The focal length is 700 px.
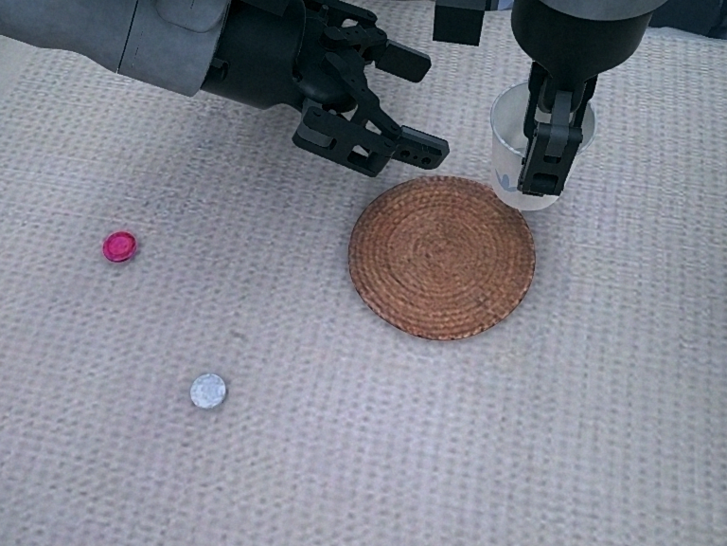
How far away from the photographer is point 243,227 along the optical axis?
2.054ft

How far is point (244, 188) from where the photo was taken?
0.645 meters

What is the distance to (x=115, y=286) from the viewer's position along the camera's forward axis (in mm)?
605

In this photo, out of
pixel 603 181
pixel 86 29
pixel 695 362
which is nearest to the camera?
pixel 86 29

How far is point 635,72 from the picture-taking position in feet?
2.248

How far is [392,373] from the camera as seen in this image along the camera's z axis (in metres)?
0.559

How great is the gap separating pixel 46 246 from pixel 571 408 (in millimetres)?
467

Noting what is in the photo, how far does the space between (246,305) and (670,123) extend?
42.5 centimetres

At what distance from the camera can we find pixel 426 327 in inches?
22.33

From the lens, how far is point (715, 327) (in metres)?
0.564

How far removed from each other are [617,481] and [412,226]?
0.850ft

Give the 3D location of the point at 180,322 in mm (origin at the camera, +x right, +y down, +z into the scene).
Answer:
(-153, 41, 587)

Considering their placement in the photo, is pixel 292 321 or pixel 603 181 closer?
pixel 292 321

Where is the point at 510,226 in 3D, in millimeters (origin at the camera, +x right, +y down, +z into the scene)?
(127, -40, 606)

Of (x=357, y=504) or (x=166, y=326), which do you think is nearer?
(x=357, y=504)

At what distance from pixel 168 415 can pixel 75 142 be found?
0.296 meters

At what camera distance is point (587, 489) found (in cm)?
51.3
